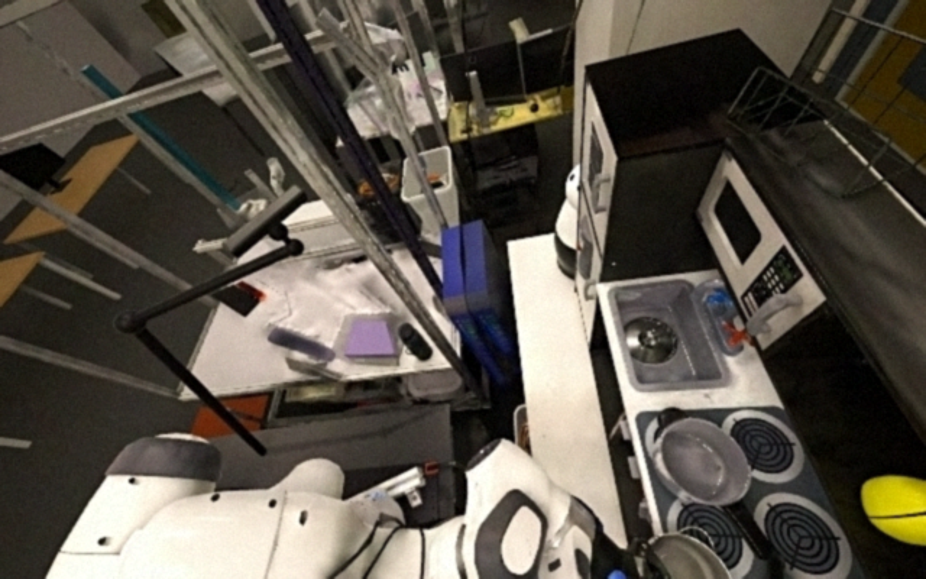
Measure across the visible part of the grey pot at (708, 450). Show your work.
Physical size ≈ 10.7 cm
Opposite edges: (703, 503), (743, 451)
Size in the image = √((743 - 703)² + (503 - 451)²) = 66 px
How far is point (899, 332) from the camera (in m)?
0.333
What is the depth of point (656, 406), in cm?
67.7
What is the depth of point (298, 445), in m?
1.143
